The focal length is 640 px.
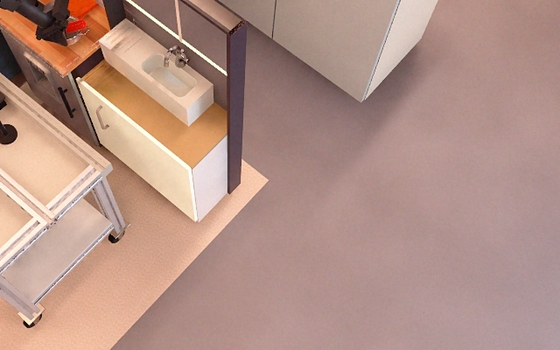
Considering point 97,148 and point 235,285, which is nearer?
point 235,285

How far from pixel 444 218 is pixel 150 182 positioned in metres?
1.041

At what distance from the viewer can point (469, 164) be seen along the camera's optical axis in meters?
2.384

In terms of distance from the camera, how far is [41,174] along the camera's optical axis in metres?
1.746

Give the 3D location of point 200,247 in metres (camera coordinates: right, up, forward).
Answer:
(-0.268, -0.245, 2.175)

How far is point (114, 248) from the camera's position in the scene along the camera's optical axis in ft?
7.056

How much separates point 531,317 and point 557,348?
0.125m

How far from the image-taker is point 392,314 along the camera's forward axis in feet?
6.972

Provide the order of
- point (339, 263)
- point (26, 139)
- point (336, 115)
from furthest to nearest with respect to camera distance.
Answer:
point (336, 115)
point (339, 263)
point (26, 139)

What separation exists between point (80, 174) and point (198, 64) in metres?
0.441

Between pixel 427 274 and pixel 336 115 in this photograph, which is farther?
pixel 336 115

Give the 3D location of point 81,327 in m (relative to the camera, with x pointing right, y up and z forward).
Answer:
(-0.628, -0.484, 2.035)

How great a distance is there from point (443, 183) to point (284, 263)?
2.172 ft

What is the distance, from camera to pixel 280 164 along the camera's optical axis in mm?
2328

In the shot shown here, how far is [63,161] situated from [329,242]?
3.046ft

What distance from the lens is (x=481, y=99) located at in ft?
8.239

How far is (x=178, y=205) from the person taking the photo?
2164 mm

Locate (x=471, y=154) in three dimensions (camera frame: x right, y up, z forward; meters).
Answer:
(0.716, 0.077, 2.403)

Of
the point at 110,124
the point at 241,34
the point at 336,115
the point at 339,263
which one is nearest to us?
the point at 241,34

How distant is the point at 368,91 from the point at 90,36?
3.347 ft

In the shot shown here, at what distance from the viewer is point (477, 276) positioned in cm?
220.2

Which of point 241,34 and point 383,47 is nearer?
point 241,34

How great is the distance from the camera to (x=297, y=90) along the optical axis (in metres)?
2.467
